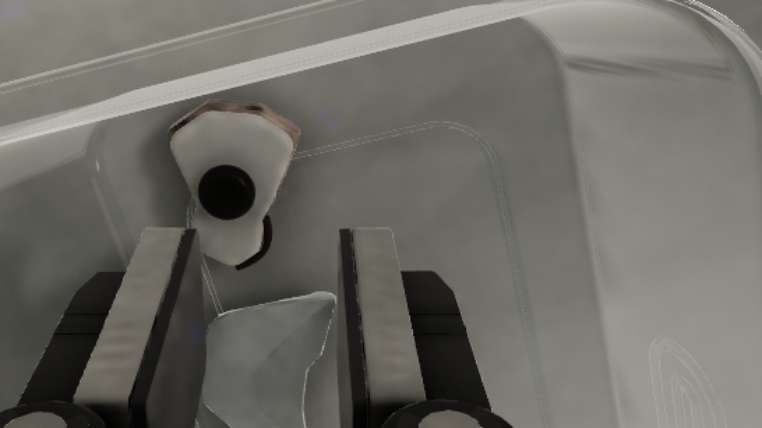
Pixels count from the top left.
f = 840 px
Measured in the wrist cam image, point (251, 186)'s vertical distance from the end effector's aim line is 3 mm up.
To center point (204, 105) on the tool axis, the gripper moves 12 mm left and 15 mm up.
Laterally, point (251, 186) lies away from the gripper tips by 5 mm left.
